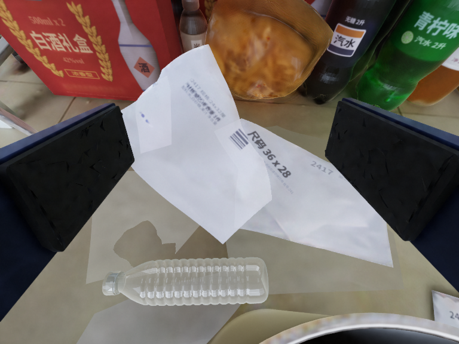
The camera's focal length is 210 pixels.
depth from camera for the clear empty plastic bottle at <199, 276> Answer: ~27.0 cm.
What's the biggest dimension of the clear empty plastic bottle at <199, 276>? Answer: ~20.9 cm.
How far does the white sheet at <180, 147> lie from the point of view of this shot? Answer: ~34.7 cm.
